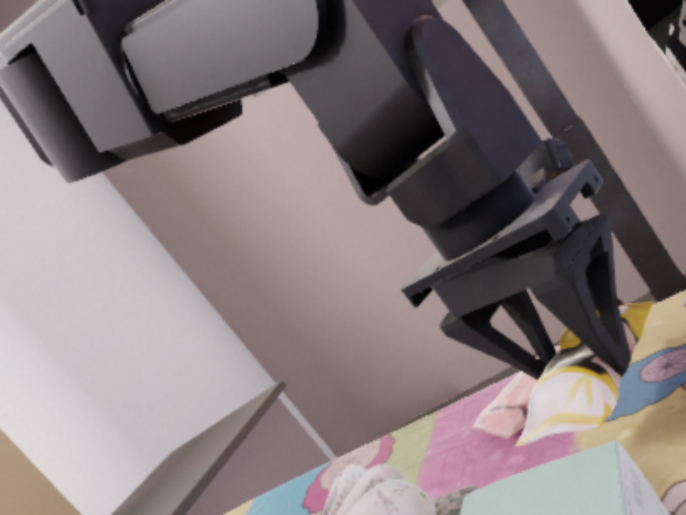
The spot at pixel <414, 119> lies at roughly 24.9 centimetres from the camera.
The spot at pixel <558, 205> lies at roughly 22.8 centimetres from the camera.
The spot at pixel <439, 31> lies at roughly 25.0 centimetres from the camera.
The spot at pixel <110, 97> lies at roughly 35.5 centimetres from the camera.
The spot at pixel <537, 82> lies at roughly 73.1 centimetres from the camera.
